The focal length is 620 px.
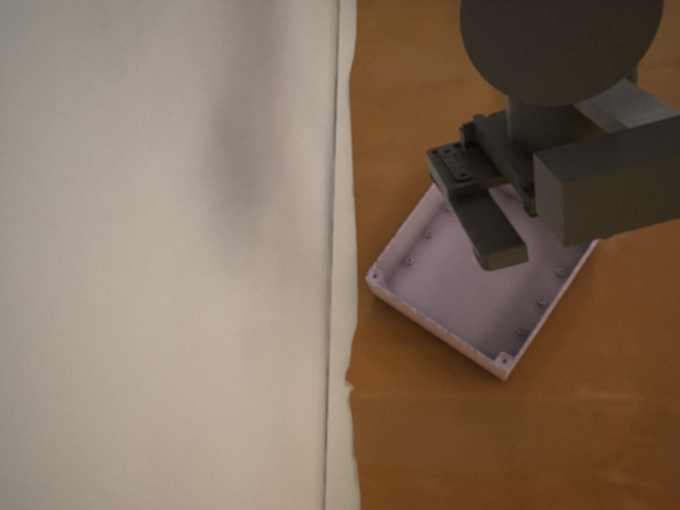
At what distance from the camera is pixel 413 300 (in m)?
0.573

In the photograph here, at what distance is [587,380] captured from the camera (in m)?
0.523

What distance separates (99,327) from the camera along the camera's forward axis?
0.224m

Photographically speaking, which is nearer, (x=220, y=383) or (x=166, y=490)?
(x=166, y=490)

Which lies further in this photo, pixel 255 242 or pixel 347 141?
pixel 347 141

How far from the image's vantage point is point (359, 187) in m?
0.626

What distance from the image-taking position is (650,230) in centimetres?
55.4

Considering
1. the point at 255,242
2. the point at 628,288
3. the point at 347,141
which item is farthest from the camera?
the point at 347,141

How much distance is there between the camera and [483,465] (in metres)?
0.517

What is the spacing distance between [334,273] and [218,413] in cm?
29.3

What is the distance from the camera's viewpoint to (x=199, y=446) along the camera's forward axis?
301mm

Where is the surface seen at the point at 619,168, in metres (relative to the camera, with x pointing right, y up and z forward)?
(0.090, 0.028, 0.199)

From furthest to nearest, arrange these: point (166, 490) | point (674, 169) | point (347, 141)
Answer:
point (347, 141) → point (166, 490) → point (674, 169)

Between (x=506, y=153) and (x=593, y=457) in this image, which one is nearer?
(x=506, y=153)

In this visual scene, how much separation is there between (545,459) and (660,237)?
220 millimetres

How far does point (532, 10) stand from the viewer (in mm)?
185

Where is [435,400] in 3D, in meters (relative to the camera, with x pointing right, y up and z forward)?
(0.083, -0.126, 0.542)

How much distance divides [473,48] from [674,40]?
524 mm

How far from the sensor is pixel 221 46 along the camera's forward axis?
0.355m

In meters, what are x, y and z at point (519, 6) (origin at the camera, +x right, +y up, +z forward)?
(0.053, 0.074, 0.185)

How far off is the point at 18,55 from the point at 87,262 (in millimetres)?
71

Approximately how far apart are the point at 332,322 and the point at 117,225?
366 millimetres

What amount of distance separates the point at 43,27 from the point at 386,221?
17.04 inches
